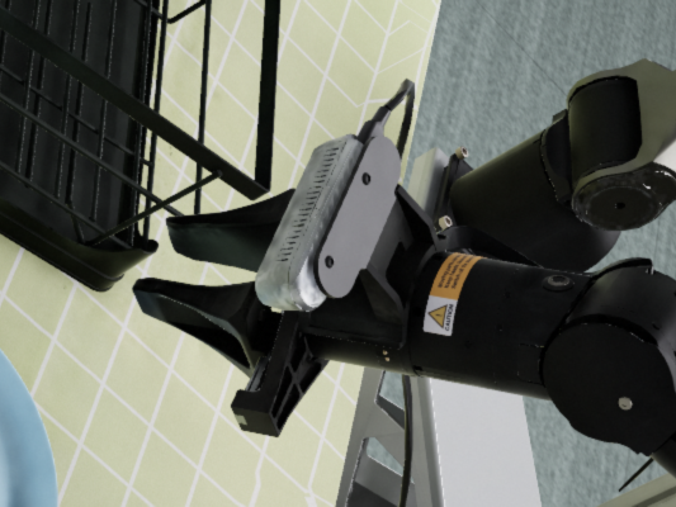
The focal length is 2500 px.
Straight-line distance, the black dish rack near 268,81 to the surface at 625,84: 0.3 meters.
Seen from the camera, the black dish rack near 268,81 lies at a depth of 1.4 meters.
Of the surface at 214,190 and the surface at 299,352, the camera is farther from the surface at 214,190.
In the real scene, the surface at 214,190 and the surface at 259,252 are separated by 0.4 meters, point to point.
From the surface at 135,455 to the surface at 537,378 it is 0.4 meters.
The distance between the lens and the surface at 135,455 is 1.4 meters.
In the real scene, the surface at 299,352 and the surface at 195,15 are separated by 0.5 meters, point to point.
